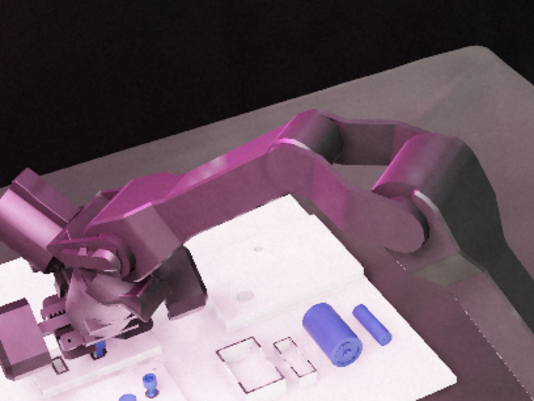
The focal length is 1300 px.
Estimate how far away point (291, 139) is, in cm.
83.6
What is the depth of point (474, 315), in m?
0.861
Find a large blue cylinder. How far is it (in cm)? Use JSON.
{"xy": [342, 347], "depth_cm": 117.4}
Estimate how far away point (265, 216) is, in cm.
137.0
